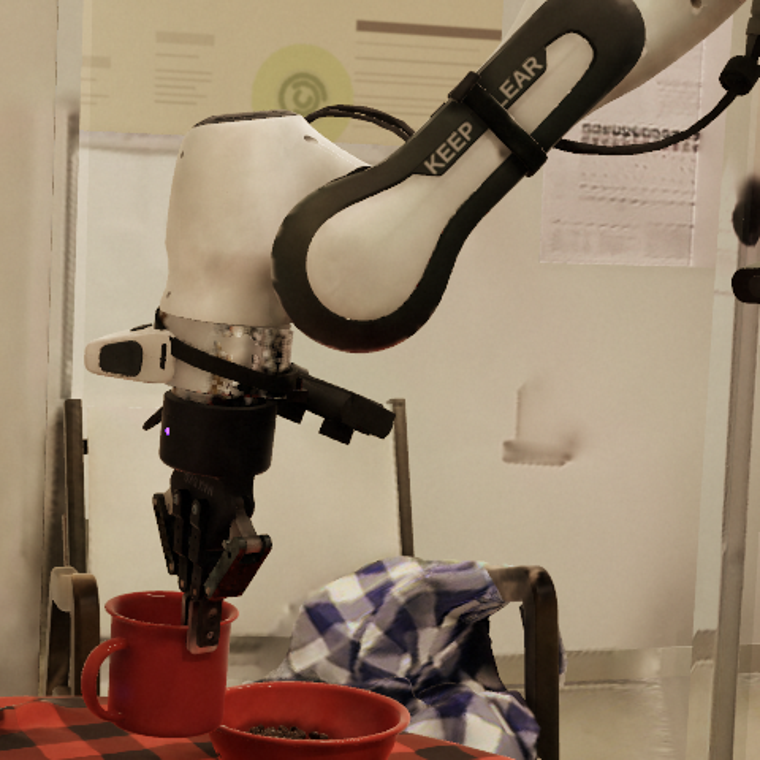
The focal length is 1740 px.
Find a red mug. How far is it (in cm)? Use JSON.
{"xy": [151, 654], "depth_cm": 115.7}
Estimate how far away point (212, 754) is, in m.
1.386
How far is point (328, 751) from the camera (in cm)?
125.4
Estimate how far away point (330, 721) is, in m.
1.389
